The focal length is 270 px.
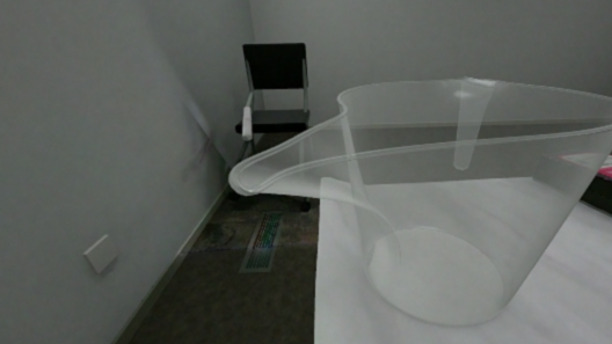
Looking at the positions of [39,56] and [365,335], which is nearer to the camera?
[365,335]

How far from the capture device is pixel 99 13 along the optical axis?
99.5 cm

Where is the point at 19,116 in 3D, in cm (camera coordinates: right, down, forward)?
(-65.2, -11.9, 72.9)

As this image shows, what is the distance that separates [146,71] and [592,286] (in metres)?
1.410

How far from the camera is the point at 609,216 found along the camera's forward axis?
0.241 metres

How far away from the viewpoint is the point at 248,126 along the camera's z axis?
1061 mm

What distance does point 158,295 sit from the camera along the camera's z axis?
112.5 centimetres

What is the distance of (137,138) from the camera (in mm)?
1110

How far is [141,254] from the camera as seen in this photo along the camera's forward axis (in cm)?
107.1

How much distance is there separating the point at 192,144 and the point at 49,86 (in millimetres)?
722

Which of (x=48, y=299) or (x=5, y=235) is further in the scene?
(x=48, y=299)

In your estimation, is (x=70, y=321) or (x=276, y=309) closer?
(x=70, y=321)

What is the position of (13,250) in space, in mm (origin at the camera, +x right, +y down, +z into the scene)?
(-647, 188, 679)

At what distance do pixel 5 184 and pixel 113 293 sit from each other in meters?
0.445

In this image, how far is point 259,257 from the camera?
127.6 centimetres

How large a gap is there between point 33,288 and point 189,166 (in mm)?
822

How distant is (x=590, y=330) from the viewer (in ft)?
0.464

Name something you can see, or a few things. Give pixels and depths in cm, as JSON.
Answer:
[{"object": "measuring cup", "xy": [483, 153], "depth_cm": 8.3}]
